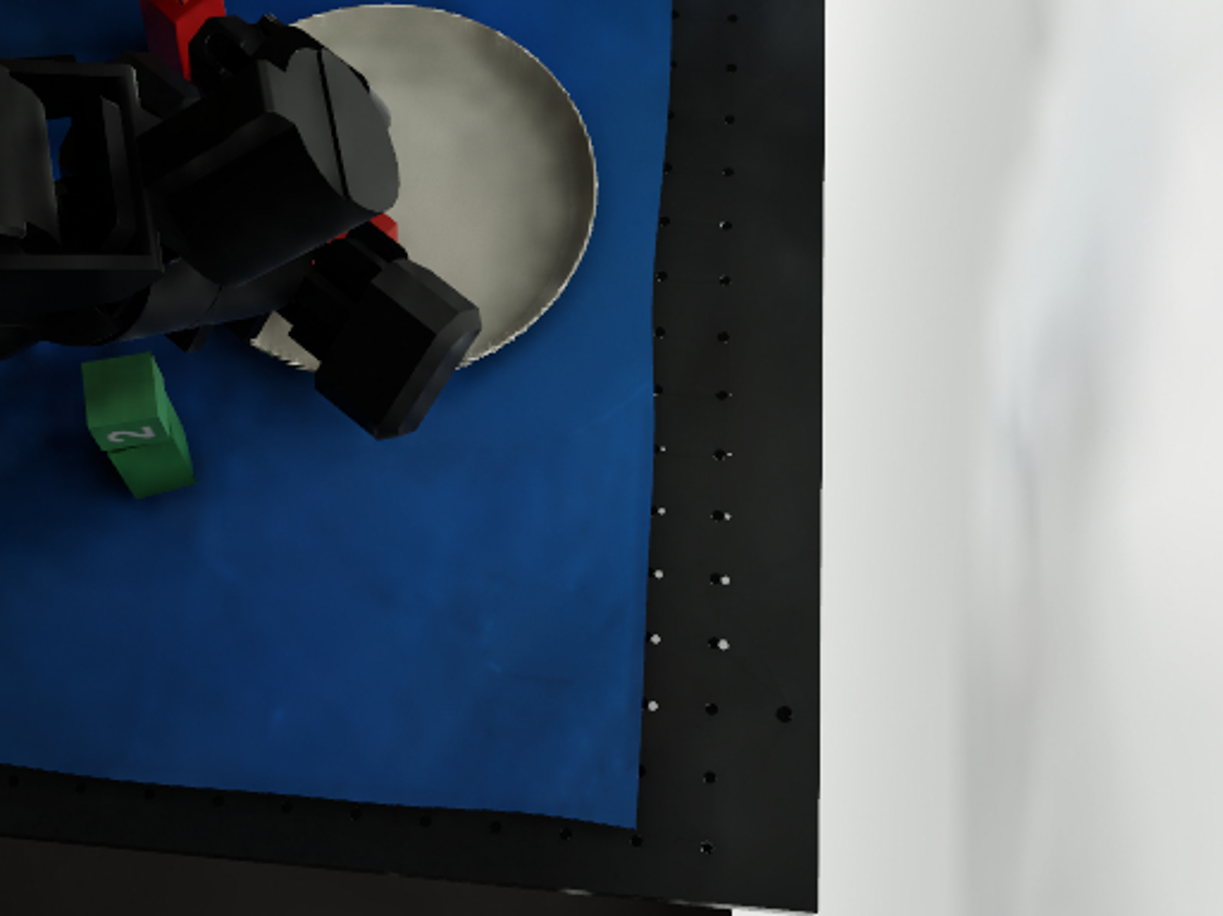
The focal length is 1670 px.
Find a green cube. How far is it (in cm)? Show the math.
Pixel: (115, 385)
Endpoints: (118, 358), (132, 445)
Apparent span = √((132 − 118)² + (445 − 358)²) = 88 px
True span ≈ 3.7 cm
Distance = focal length × true span / apparent span = 1670 × 3.7 / 88 = 70.2 cm
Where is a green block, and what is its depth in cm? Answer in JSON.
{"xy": [156, 468], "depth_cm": 72.1}
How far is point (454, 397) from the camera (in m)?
0.76
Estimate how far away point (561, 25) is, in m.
0.83
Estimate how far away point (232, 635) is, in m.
0.72
